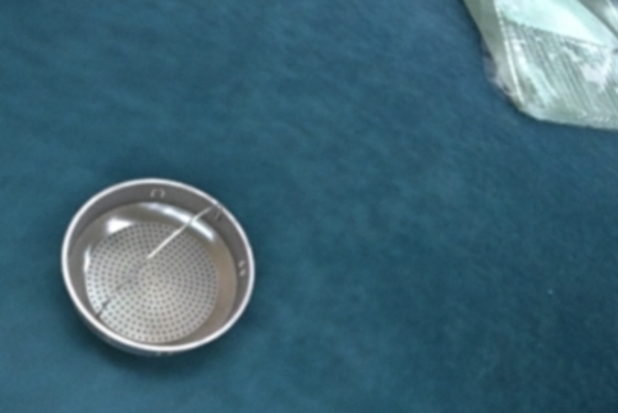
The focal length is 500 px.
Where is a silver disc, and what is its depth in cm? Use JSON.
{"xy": [180, 299], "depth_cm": 14.7}
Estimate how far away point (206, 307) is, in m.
0.149
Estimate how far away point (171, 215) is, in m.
0.157
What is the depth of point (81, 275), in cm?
13.8
